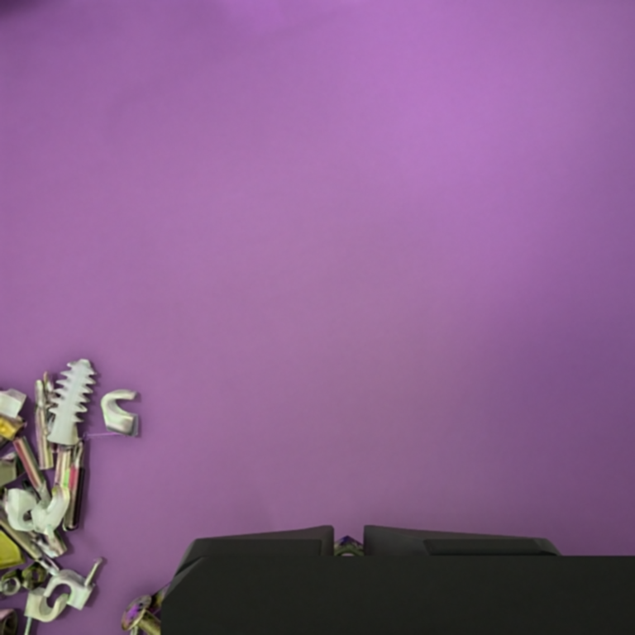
Operator: Need depth of the white cable clip near [80, 590] from the camera.
Robot: Close to 20.5 centimetres.
Operator: In the gripper's camera frame: up or down to point at the white cable clip near [80, 590]?
Robot: Looks like down.
Operator: gripper to the white cable clip near [80, 590]: go left or go right?
Robot: Left, that's it.
